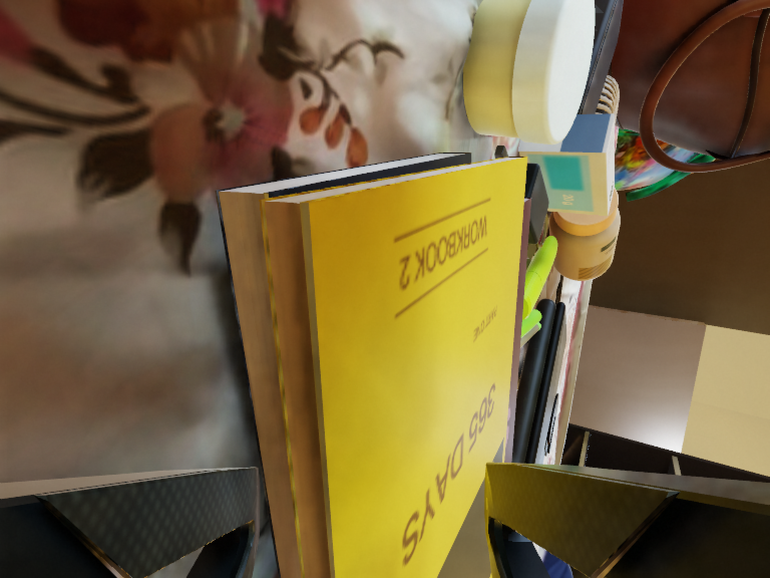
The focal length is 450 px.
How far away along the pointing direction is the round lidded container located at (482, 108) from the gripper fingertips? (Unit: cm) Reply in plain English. The approach-axis offset between the TCP and the round lidded container located at (482, 108) is 10.5 centimetres.
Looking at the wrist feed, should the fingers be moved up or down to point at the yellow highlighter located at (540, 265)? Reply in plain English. In the wrist camera frame, the gripper points at the yellow highlighter located at (540, 265) by going up.
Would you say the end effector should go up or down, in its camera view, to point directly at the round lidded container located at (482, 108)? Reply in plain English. Judging by the wrist camera, the tool tip reaches alignment with the round lidded container located at (482, 108) by moving up.
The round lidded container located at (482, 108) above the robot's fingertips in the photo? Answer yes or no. Yes.
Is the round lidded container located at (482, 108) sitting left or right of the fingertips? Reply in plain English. Aligning the TCP with the round lidded container located at (482, 108) requires a shift to the right.
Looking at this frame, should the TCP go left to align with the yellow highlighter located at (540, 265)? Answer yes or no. No
